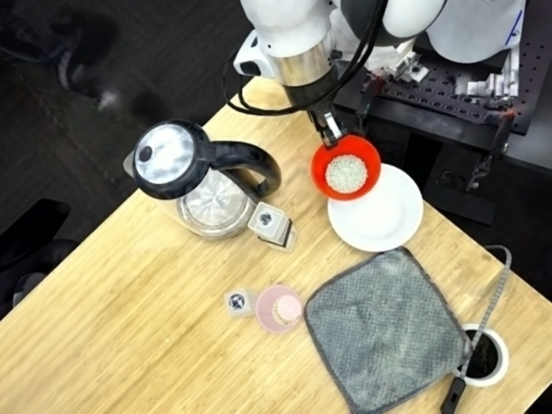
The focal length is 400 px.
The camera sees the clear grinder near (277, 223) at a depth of 602 millimeters.
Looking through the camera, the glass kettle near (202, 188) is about 579 millimeters away.
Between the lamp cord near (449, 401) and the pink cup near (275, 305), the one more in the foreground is the lamp cord.
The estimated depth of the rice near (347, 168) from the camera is 667 millimeters.
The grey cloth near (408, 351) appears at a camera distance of 644 millimeters.
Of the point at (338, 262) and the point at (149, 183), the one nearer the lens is the point at (149, 183).
